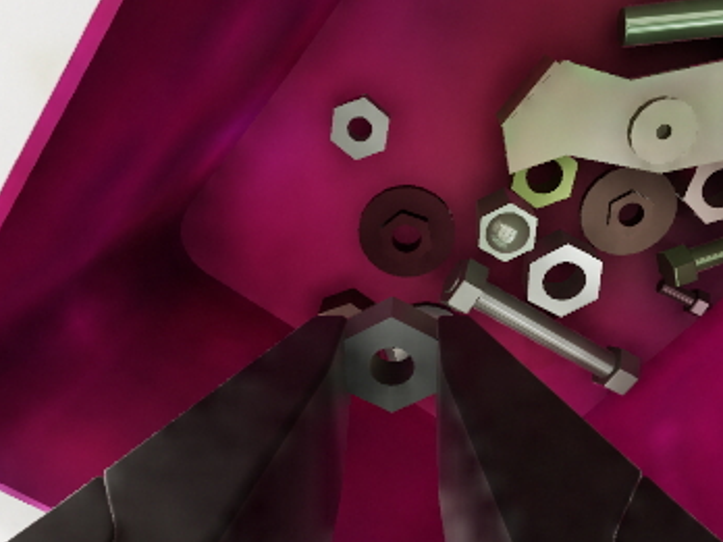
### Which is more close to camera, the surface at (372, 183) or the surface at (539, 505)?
surface at (539, 505)

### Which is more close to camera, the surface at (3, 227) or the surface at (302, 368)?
surface at (302, 368)

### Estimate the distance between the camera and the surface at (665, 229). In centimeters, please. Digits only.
13.1

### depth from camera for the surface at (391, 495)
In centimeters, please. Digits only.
13.8

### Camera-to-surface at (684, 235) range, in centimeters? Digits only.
13.4

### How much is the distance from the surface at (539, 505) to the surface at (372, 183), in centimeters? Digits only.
10.7

